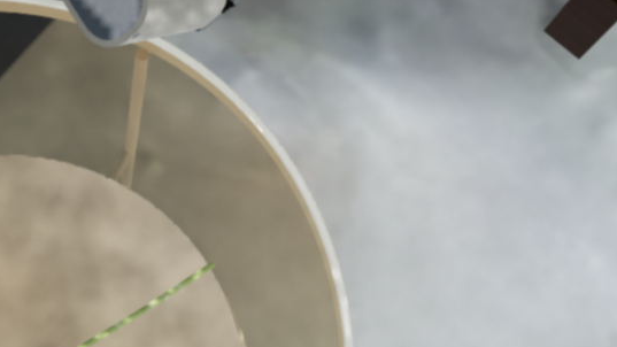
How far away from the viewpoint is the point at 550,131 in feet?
5.439

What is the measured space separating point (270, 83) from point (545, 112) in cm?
32.7

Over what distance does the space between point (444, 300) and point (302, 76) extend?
12.09 inches

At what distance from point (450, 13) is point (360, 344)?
1.343ft

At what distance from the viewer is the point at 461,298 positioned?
160.9 centimetres

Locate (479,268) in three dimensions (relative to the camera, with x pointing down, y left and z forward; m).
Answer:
(0.110, -0.197, 1.618)

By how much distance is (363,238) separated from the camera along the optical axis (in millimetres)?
1612

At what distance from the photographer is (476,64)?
1.666 m

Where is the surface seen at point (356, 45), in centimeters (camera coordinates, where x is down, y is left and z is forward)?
(-15.1, -5.7, 165.7)

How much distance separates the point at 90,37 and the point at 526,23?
100.7 centimetres

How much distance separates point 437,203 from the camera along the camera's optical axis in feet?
5.342

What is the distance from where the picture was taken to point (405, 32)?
1.666 meters

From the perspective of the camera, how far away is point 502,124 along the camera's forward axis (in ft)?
5.427

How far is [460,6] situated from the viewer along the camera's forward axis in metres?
1.678

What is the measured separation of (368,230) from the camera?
1615 mm

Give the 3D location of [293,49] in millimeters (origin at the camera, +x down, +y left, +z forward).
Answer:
(-144, 17, 1649)

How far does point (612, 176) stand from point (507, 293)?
0.634 feet

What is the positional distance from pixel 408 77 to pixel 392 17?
75mm
